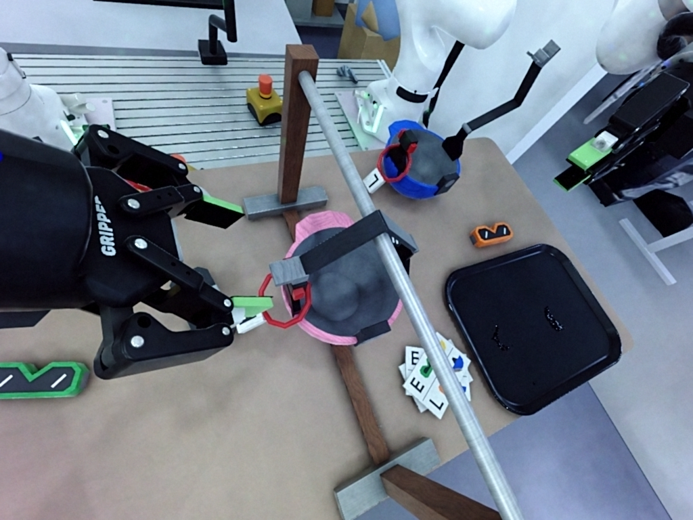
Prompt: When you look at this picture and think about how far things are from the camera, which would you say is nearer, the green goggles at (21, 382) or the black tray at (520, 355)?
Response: The green goggles

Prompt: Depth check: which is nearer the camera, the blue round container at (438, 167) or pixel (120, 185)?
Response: Pixel (120, 185)

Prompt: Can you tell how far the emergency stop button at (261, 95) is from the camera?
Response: 746 millimeters

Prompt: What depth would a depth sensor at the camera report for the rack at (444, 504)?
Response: 265 millimeters

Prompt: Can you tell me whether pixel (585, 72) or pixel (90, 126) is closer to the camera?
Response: Pixel (90, 126)

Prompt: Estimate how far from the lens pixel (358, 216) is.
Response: 588 millimeters

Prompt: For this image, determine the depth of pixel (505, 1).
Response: 546 millimeters

